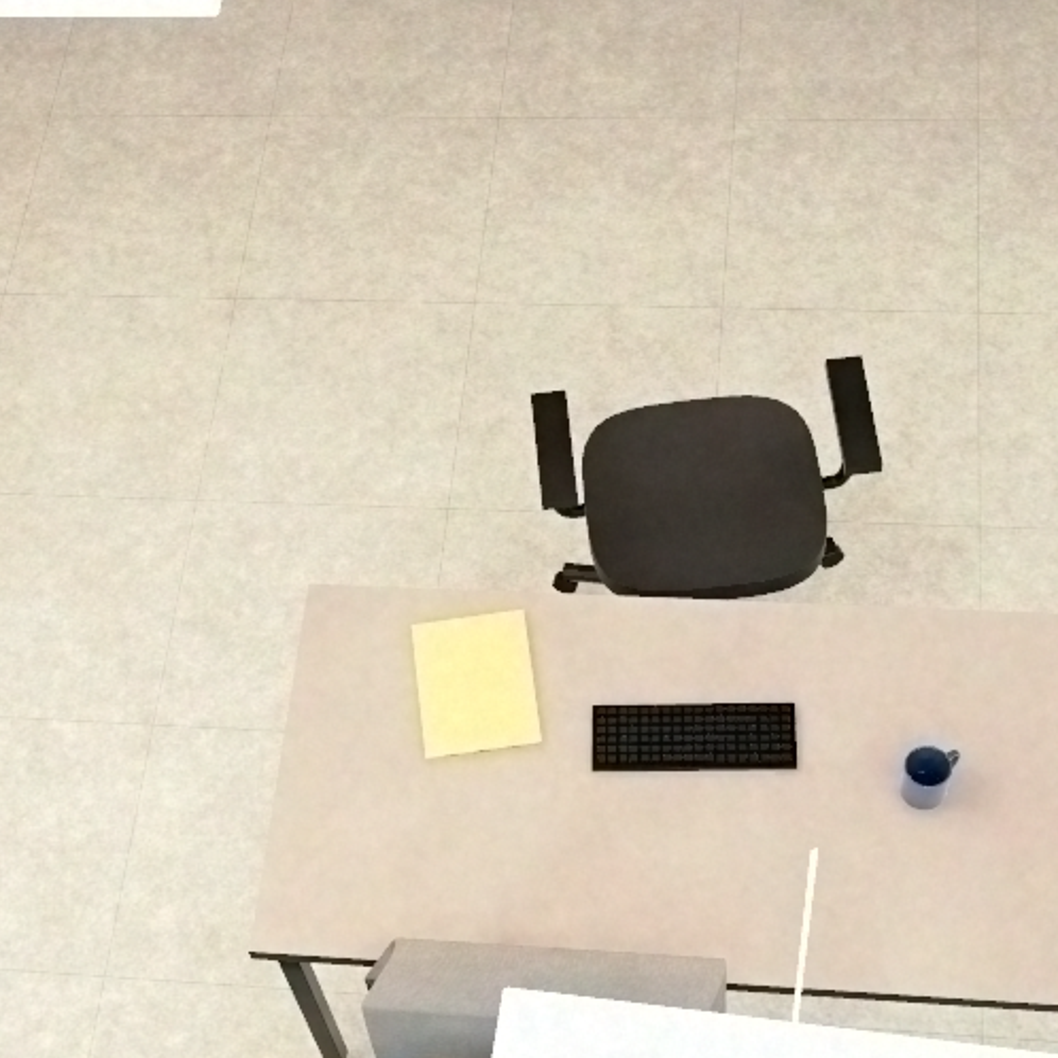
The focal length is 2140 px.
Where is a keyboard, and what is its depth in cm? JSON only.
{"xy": [740, 727], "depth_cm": 378.6}
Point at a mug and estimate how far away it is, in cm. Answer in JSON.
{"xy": [929, 778], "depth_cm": 371.5}
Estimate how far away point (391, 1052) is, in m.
3.750
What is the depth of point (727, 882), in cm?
367.3
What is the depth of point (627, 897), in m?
3.680
